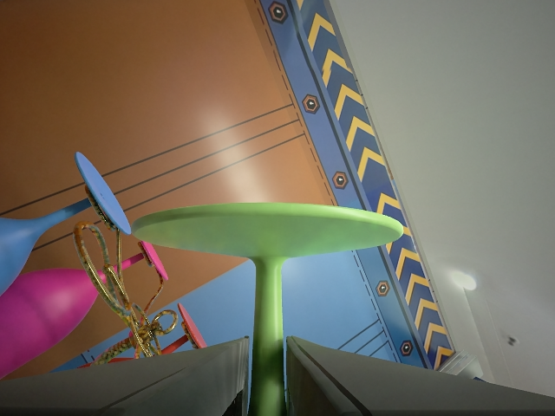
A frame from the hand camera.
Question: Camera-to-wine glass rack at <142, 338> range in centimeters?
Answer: approx. 23.0 cm

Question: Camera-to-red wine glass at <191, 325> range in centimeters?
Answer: approx. 34.0 cm

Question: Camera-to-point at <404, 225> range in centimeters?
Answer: approx. 81.1 cm

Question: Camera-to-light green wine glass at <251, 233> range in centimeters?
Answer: approx. 6.2 cm

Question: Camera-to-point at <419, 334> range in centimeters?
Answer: approx. 83.5 cm

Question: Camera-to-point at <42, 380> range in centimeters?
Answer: approx. 2.7 cm

